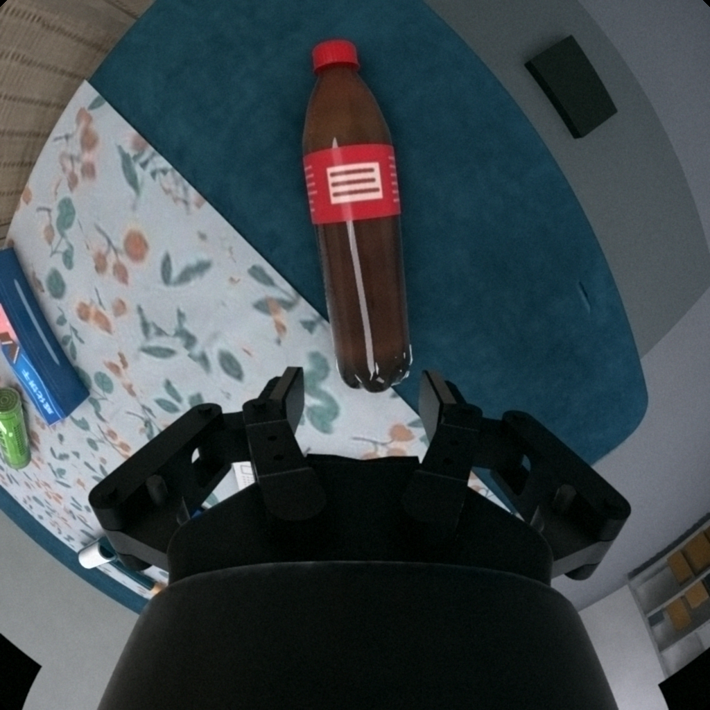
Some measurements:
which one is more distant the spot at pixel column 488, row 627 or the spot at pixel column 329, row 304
spot at pixel column 329, row 304
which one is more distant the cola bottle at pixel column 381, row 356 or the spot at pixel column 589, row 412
spot at pixel column 589, row 412
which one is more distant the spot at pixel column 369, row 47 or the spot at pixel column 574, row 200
spot at pixel column 574, row 200
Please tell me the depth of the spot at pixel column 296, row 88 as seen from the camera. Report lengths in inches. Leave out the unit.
7.8
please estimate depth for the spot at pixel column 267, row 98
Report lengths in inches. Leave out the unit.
8.0
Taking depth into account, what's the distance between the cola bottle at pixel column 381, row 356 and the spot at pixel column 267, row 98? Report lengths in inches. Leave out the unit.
8.4
